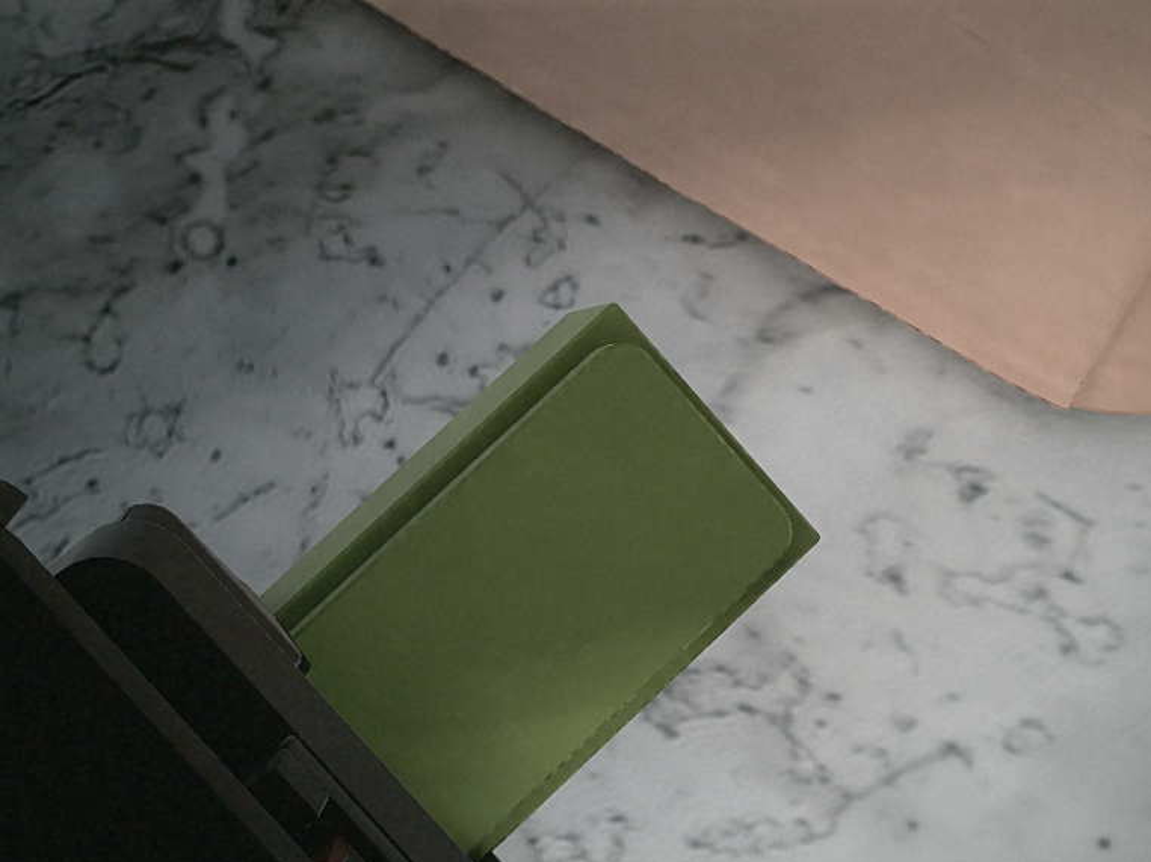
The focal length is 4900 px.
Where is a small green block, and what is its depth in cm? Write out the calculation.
Pixel: (521, 657)
Edge pixels: (420, 448), (652, 699)
Size in pixels = √((652 - 420)² + (699 - 448)²) = 342 px
Actual size ≈ 3.4 cm
Distance from the camera = focal length · actual size / size in pixels = 4900 · 3.4 / 342 = 48.7 cm
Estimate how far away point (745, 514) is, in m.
0.48
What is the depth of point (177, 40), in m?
0.66
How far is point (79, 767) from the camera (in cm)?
38.4
